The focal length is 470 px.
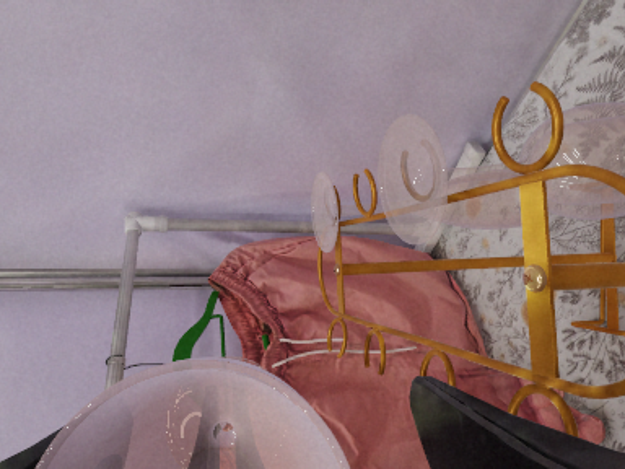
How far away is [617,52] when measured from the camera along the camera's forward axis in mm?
542

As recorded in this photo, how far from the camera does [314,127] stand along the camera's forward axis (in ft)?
2.294

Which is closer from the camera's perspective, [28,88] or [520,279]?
[28,88]

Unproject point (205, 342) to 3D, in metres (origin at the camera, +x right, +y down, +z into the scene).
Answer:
(-0.193, 0.196, 0.848)

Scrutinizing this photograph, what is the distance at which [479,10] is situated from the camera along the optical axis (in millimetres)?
604

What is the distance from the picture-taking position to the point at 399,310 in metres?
0.716

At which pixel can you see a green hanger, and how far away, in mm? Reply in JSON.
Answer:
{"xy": [181, 349], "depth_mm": 622}

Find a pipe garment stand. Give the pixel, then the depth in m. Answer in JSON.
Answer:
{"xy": [116, 373], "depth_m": 0.570}

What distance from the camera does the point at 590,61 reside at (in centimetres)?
57.6

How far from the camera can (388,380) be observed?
629 millimetres

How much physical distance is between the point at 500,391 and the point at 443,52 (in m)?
0.458

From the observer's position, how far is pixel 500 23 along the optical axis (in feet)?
2.043

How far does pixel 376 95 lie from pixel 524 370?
541mm

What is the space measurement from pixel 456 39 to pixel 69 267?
0.741 m

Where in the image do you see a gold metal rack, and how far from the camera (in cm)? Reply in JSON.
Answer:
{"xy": [542, 277], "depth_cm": 18.2}

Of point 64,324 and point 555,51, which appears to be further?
point 64,324

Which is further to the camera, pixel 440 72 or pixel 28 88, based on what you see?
pixel 440 72

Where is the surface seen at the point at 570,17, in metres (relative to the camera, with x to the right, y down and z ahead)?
(0.333, -0.281, 0.634)

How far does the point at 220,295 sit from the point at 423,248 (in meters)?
0.401

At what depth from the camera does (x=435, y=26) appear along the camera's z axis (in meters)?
0.610
